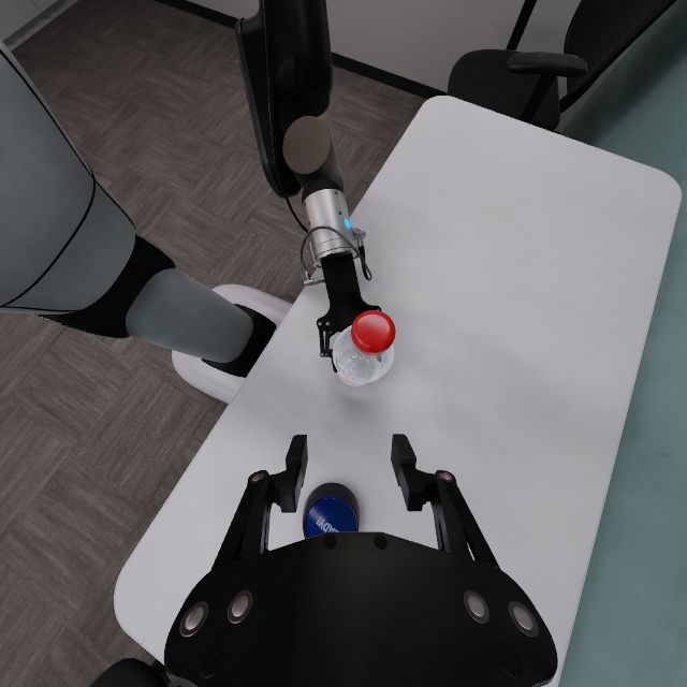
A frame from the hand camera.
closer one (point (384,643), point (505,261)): point (384,643)
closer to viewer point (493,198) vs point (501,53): point (493,198)
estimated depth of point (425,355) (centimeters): 38
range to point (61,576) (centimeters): 93
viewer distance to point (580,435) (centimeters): 34
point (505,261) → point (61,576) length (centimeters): 206
